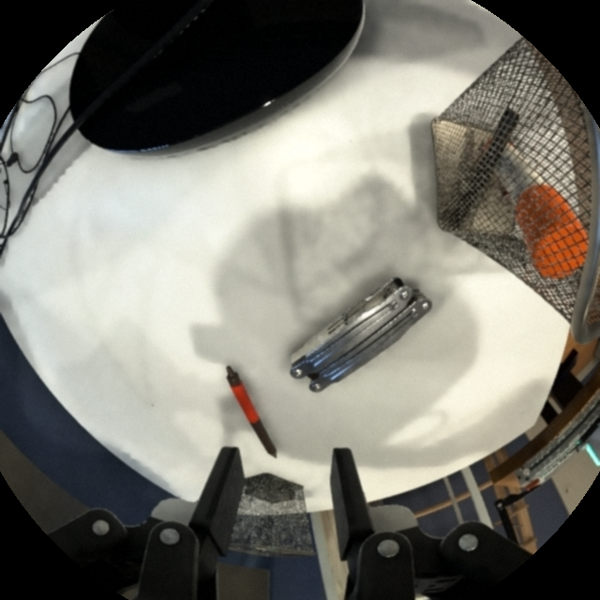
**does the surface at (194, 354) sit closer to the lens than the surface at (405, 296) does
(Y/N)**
N

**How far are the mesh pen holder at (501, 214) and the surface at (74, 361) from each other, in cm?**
42.6cm

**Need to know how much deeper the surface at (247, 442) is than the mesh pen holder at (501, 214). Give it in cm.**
10.0cm

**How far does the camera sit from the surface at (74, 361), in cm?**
18.3cm

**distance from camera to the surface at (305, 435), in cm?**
20.5cm

